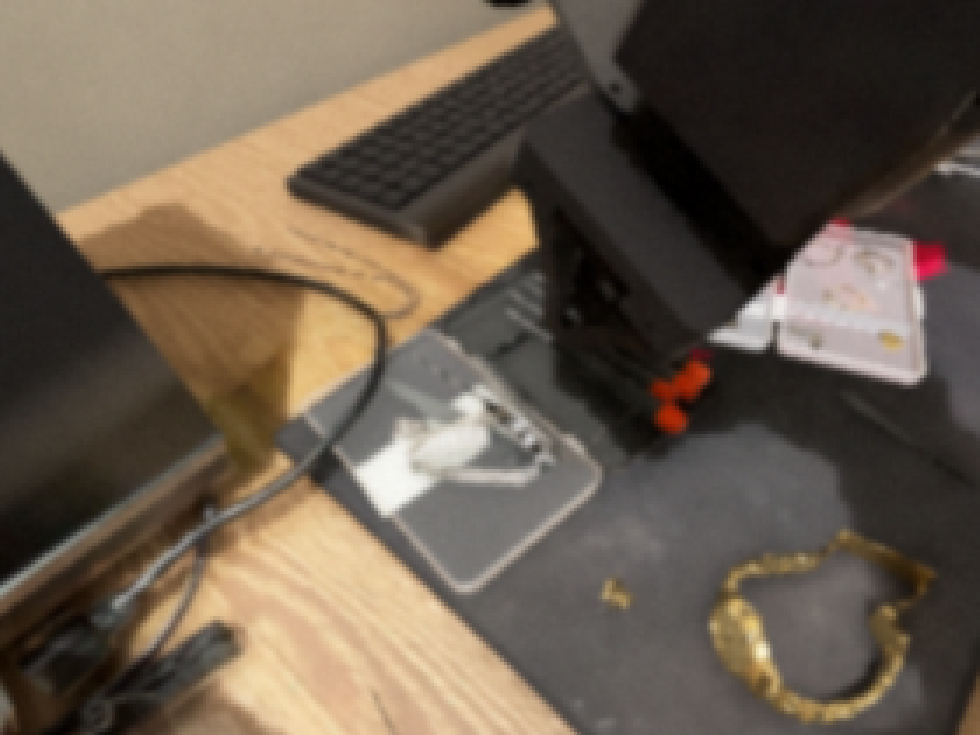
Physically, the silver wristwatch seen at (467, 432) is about 5.9 cm in length.
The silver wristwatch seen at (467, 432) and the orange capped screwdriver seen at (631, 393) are 7.5 cm apart.
